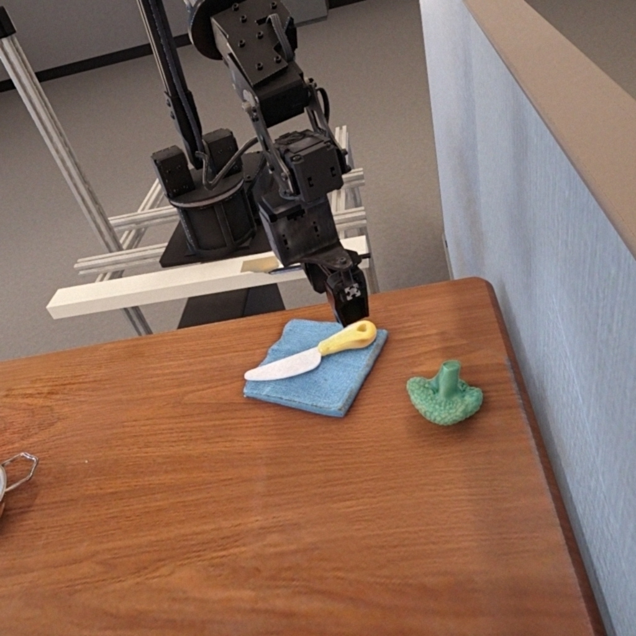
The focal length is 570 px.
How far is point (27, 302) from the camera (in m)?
2.060
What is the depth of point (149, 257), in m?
0.769
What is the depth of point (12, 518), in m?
0.460
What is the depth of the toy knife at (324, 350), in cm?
51.2
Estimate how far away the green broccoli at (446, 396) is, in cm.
41.4
